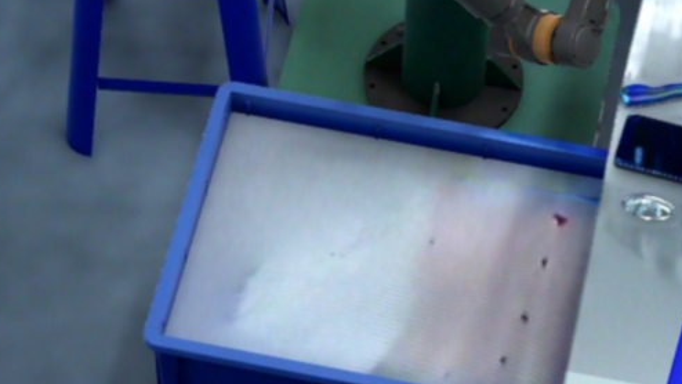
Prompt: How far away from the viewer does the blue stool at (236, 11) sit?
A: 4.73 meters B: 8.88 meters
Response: A

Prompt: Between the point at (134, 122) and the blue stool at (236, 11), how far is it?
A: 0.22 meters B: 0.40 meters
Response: B

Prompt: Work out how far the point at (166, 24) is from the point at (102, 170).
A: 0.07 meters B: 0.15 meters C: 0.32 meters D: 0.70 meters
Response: C

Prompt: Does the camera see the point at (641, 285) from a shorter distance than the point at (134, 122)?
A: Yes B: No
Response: A

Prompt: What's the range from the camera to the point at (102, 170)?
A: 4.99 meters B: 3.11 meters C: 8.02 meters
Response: A

